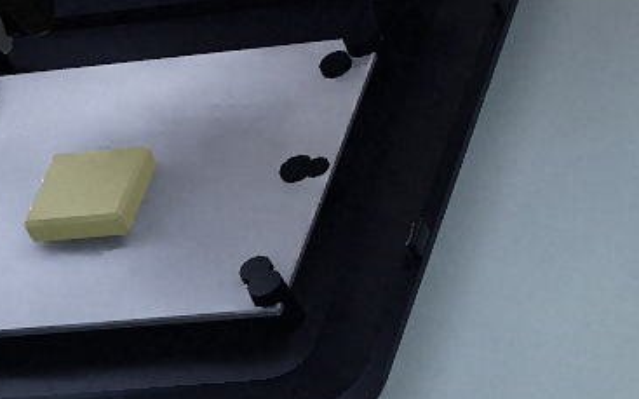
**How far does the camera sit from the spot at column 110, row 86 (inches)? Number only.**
23.1

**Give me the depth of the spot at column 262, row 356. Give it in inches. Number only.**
21.3

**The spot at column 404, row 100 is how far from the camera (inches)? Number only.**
22.4

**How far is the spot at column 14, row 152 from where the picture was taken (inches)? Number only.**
23.0

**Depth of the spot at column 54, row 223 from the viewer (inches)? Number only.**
22.1

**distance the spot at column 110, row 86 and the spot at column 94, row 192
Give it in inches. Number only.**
1.1

